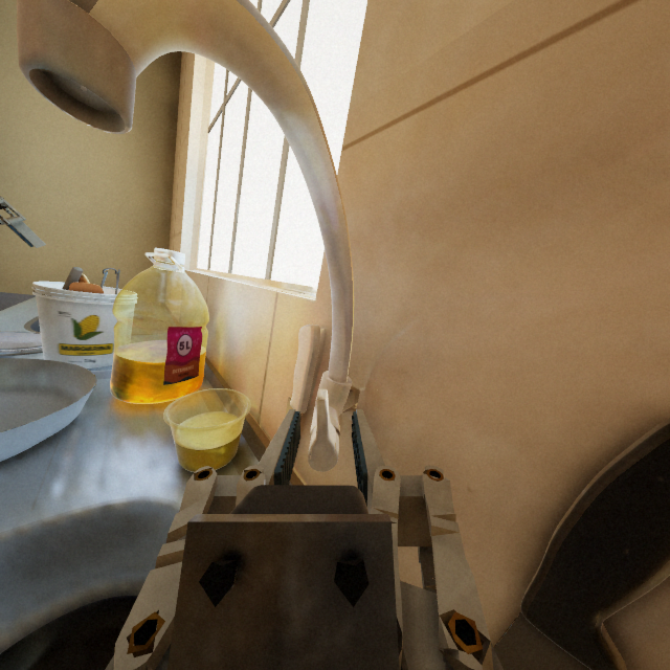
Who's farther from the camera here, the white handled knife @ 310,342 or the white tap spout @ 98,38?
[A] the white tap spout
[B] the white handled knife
B
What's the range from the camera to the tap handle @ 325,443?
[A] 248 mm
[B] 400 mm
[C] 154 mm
C
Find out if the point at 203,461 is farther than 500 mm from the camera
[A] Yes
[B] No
B
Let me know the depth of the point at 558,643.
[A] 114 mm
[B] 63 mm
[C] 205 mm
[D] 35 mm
A
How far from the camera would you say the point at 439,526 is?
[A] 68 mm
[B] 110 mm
A
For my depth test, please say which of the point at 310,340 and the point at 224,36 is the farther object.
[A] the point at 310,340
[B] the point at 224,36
A
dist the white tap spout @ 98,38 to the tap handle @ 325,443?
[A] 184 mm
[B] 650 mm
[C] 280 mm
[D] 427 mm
A
